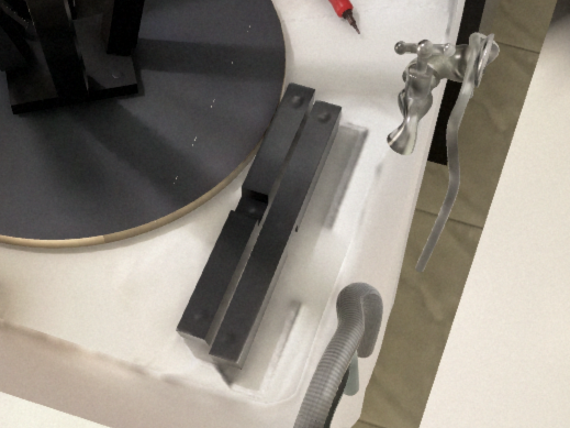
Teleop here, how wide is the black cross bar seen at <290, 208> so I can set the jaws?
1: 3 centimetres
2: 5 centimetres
1

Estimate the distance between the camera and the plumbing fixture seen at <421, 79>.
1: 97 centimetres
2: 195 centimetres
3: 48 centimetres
1

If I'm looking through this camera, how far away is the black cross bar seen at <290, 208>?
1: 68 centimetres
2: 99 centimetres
2

